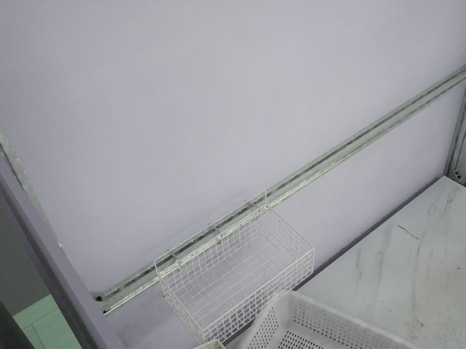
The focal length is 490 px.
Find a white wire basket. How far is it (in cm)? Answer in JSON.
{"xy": [200, 329], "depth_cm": 79.9}
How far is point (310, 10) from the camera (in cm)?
85.4
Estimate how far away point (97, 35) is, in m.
0.63
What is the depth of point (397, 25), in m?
1.04
